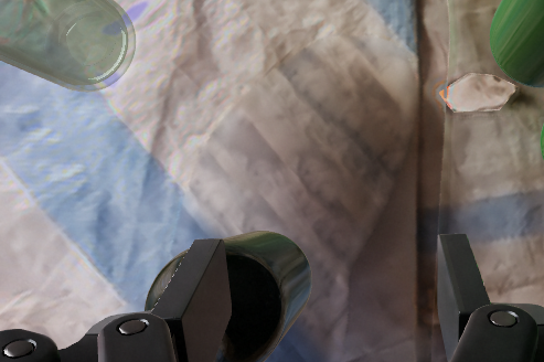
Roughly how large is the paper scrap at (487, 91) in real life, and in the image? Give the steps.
True span ≈ 5.3 cm
Edge pixels: (439, 93), (515, 90)
Span in pixels = √((515 - 439)² + (93 - 90)²) = 76 px
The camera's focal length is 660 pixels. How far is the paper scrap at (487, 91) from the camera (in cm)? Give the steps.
Depth = focal length × true span / span in pixels = 660 × 5.3 / 76 = 46.0 cm
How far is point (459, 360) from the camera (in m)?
0.104
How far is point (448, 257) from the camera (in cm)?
14.5
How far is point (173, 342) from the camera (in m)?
0.126
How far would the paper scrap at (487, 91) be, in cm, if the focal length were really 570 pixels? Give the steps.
Depth = focal length × true span / span in pixels = 570 × 5.3 / 76 = 39.8 cm
